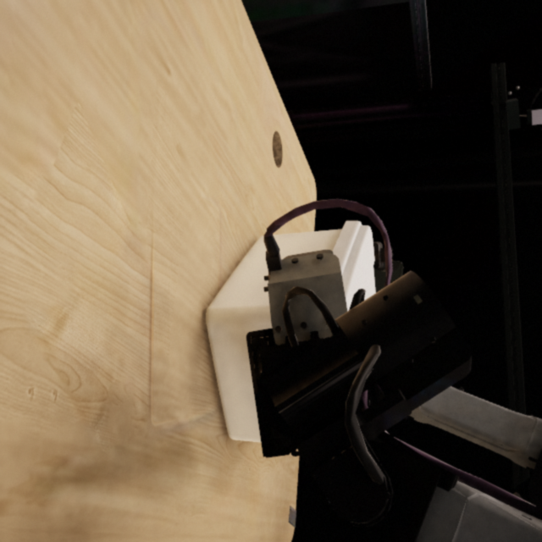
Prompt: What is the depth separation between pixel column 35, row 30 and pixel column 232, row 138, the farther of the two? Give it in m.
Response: Just about 0.334 meters.

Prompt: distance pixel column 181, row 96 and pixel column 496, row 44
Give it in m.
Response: Approximately 1.842 meters.

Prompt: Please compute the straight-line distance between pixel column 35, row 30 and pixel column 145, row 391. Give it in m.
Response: Approximately 0.271 meters.

